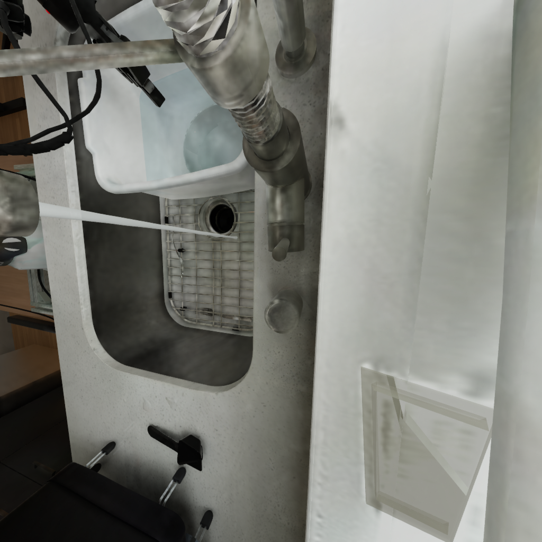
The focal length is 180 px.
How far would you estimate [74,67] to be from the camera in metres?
0.072

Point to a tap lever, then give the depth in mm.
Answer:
[293, 234], 193 mm

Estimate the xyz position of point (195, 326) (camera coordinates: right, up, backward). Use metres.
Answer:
(-0.242, -0.177, -0.590)

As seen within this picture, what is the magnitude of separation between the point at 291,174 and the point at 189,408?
43.4 centimetres

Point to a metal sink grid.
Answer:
[183,308]

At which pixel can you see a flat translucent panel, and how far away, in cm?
[414, 424], 8.8 cm

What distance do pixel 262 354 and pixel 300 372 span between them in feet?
0.213

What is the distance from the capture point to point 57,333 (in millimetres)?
437

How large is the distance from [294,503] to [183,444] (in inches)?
8.55

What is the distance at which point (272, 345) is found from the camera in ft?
0.959

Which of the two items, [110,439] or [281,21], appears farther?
[110,439]

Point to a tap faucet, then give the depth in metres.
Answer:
(261,117), 0.105 metres

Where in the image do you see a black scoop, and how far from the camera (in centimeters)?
(190, 456), 33.9 centimeters

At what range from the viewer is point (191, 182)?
13.44 inches

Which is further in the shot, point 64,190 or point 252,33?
point 64,190

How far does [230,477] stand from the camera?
345 mm

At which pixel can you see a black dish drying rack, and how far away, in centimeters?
[80, 478], 35.2 centimeters

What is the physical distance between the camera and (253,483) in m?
0.333

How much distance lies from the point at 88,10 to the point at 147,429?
70.9 centimetres

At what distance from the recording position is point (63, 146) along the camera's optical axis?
36.5cm

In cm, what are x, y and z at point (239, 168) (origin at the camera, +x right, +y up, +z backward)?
(-5.3, 17.4, -31.2)

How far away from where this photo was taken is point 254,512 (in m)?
0.339

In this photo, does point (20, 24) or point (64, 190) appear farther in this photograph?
point (64, 190)
